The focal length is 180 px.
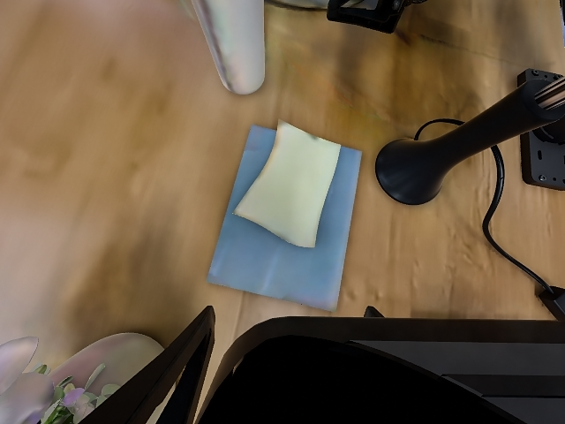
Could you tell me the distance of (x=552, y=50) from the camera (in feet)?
1.023

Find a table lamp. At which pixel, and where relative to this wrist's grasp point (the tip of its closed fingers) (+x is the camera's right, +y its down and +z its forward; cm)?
(398, 170), offset (15.1, -12.1, 12.2)

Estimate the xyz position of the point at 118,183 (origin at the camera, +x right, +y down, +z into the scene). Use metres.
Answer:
(-0.223, -0.039, 0.239)

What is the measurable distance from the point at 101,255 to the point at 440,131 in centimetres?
51.4

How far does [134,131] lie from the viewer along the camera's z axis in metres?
0.252

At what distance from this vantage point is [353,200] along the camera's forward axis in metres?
0.242

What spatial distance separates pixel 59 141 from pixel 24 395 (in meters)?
0.298

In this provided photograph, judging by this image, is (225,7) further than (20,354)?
Yes

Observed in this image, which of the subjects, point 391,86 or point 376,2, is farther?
point 376,2

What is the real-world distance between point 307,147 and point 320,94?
108 mm

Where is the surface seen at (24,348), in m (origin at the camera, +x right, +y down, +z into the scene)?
(-0.136, 0.072, 0.092)

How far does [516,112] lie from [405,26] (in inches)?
12.04

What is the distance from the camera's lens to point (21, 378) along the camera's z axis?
0.102 metres

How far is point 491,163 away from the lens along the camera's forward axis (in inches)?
10.60

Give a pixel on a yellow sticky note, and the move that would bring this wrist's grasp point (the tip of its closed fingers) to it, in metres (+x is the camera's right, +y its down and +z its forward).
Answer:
[313,158], offset (0.038, -0.137, 0.124)

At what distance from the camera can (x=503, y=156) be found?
0.893 ft

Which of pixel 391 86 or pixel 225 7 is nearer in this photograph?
pixel 225 7

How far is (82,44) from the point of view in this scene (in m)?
0.271

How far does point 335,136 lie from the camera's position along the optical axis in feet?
0.869
